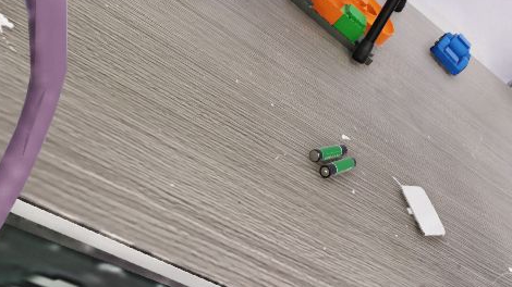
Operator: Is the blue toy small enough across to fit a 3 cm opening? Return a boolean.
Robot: False
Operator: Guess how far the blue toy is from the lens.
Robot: Approx. 83.5 cm.
